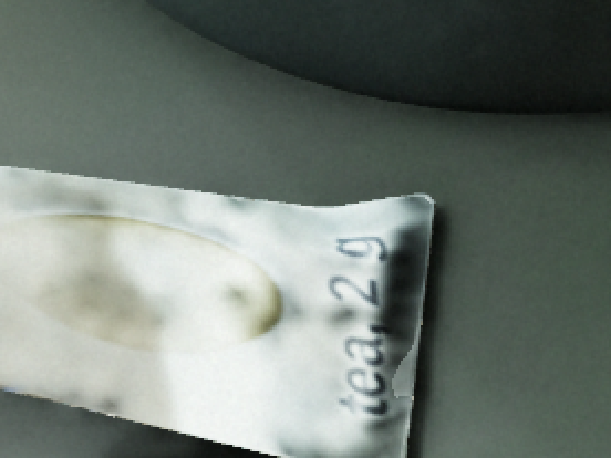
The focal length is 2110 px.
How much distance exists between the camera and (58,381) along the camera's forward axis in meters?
0.254

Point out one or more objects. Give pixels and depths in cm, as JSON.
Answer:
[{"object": "small white packet", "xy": [342, 284], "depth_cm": 27.9}]

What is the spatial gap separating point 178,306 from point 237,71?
0.058 metres

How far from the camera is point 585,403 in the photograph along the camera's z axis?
27.2 centimetres

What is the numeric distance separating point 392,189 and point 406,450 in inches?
1.84

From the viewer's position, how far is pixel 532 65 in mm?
294

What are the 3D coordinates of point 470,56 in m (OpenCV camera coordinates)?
(0.023, -0.024, 0.293)

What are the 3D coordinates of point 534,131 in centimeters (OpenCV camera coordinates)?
(3.3, -1.4, 30.4)

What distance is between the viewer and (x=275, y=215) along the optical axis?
28.6 centimetres

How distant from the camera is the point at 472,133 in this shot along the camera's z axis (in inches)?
11.97

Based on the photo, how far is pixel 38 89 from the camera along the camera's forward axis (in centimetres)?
31.2

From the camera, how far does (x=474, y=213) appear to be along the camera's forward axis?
29.4 cm

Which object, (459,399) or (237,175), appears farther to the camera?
(237,175)

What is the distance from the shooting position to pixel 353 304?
0.277 m

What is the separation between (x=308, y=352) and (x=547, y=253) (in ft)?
0.132

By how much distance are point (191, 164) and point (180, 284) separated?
3.7 centimetres
